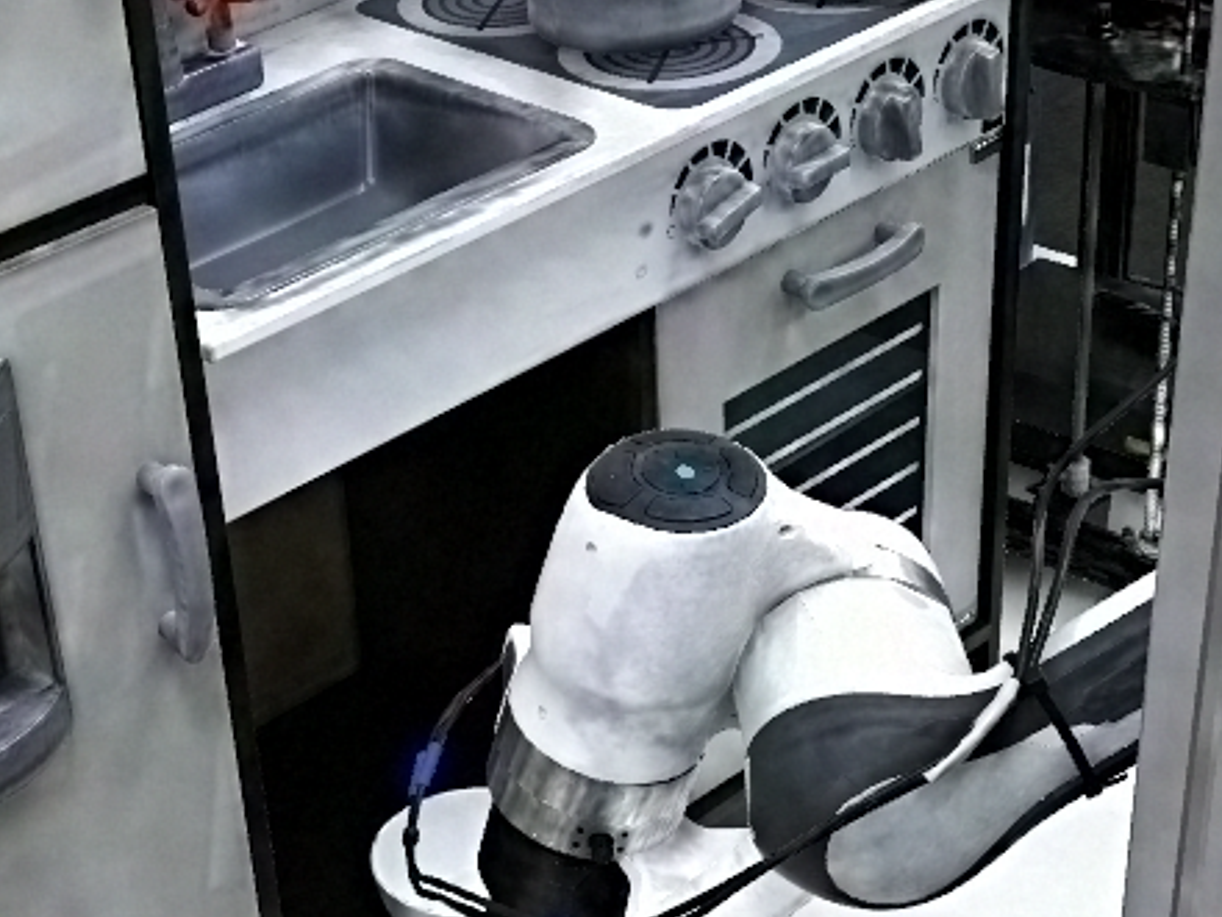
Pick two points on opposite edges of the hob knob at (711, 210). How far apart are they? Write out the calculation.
True span ≈ 4.4 cm
Edges: (689, 240), (741, 172)
Apparent span = √((741 - 689)² + (240 - 172)²) = 86 px
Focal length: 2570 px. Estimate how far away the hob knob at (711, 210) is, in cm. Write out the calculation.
Distance = focal length · true span / apparent span = 2570 · 4.4 / 86 = 131.5 cm
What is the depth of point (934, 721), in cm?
96.2
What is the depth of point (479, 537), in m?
1.521
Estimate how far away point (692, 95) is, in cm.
130.2
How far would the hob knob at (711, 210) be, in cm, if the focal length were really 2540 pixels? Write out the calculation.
Distance = focal length · true span / apparent span = 2540 · 4.4 / 86 = 130.0 cm
